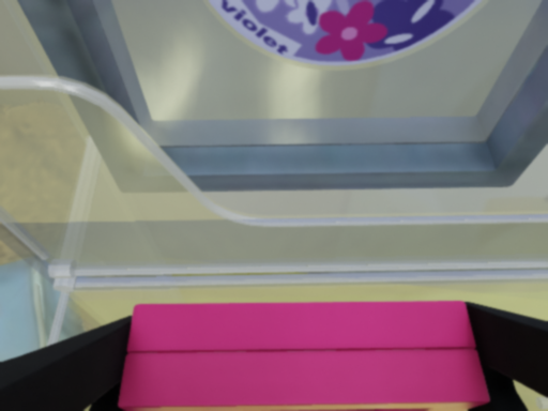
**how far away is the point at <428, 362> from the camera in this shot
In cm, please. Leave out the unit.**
8.1

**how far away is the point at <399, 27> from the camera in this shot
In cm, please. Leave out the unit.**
8.1

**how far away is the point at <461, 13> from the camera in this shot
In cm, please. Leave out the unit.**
7.9

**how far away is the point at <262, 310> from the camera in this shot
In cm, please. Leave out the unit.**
8.5

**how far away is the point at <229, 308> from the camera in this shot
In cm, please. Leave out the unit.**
8.6

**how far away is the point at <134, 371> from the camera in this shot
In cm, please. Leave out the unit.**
7.9

